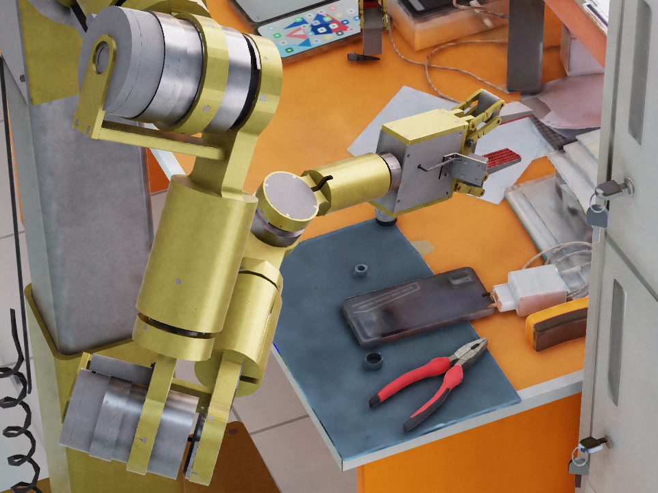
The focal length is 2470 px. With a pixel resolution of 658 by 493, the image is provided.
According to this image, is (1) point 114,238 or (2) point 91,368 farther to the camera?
(1) point 114,238

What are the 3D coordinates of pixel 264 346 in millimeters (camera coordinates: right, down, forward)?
(-61, 95, 2347)

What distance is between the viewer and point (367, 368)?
2.716m

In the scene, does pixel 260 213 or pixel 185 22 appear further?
pixel 260 213

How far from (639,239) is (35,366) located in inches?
33.71

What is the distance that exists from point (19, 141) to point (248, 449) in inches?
33.76

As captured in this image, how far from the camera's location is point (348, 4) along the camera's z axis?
3213 millimetres

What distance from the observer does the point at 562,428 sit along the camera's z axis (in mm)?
2759

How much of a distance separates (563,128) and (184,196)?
87.5 centimetres

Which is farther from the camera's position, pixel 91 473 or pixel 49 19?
pixel 91 473

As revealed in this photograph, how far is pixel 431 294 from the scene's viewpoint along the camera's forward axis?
2.790m

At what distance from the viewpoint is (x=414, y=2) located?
10.309 ft

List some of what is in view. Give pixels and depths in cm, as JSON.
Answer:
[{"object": "red handled pliers", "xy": [476, 348], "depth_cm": 271.9}, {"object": "dark grey phone", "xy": [383, 322], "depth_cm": 275.9}, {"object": "dark grey slab", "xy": [530, 11], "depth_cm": 299.3}, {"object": "keys", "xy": [579, 469], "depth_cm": 266.6}, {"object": "pale pink paper", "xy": [580, 109], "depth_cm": 303.4}]

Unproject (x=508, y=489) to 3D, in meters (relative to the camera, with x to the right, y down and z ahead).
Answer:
(0.203, 0.275, 2.790)

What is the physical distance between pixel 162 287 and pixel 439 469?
24.08 inches

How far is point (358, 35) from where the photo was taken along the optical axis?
10.382 feet

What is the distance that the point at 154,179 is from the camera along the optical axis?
167.38 inches

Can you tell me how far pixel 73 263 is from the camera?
8.959 ft
